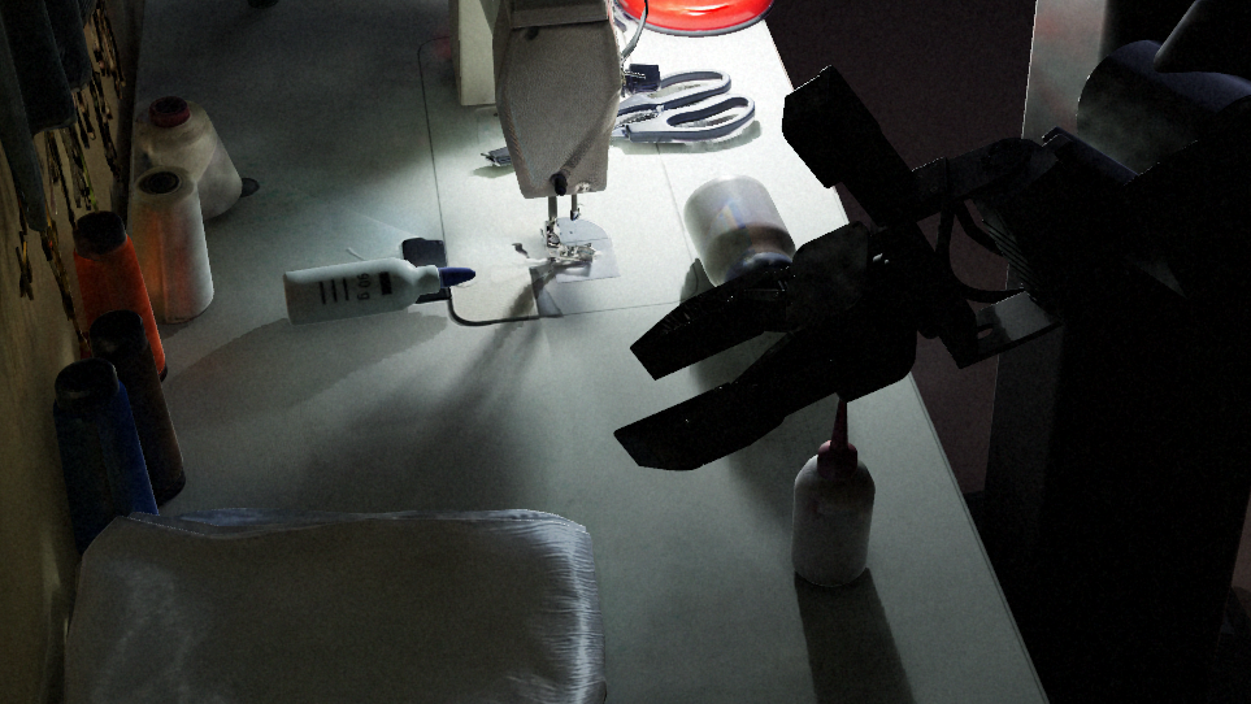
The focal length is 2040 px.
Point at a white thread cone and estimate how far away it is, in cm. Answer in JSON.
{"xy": [172, 243], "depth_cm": 139.3}
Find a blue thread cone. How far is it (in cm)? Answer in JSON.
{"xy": [101, 470], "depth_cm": 119.7}
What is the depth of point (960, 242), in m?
2.791
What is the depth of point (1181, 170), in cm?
97.5
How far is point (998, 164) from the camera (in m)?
1.018
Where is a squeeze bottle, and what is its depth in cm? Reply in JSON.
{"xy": [824, 557], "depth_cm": 120.3}
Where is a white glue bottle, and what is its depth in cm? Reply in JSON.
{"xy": [303, 303], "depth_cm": 140.9}
